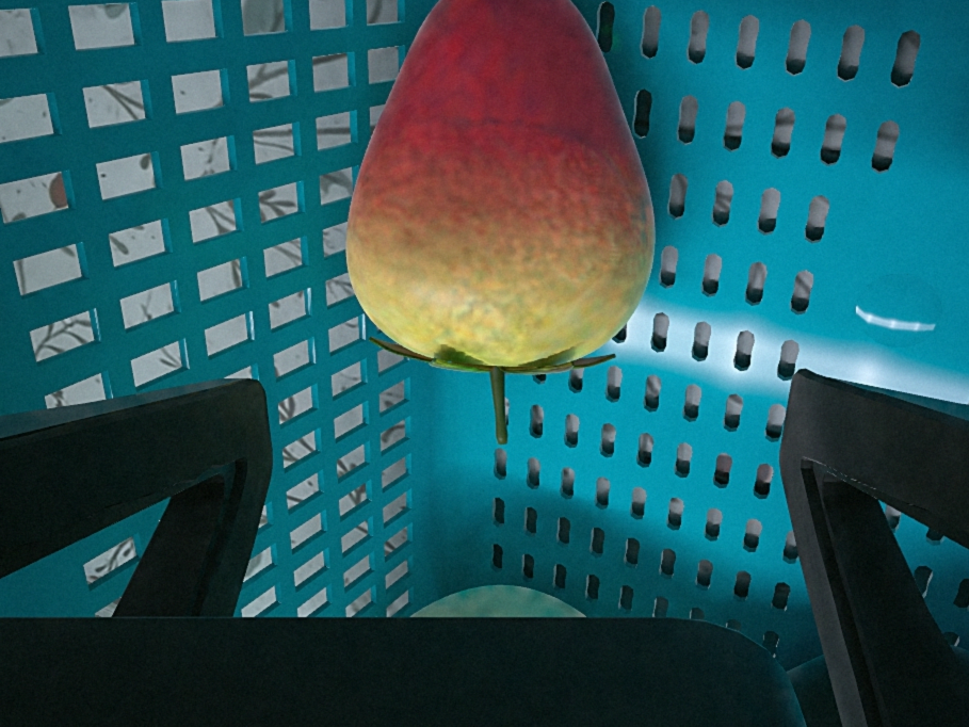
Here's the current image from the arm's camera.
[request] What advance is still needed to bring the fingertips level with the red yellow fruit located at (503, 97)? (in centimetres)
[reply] 3.8
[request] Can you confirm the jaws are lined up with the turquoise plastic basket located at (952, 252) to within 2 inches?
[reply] No.
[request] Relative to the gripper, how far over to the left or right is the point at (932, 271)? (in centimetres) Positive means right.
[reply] 7.4
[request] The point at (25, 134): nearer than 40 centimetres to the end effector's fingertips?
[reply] Yes.
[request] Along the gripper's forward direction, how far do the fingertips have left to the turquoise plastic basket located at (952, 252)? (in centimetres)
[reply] 4.6
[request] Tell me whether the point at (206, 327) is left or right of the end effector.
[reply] left
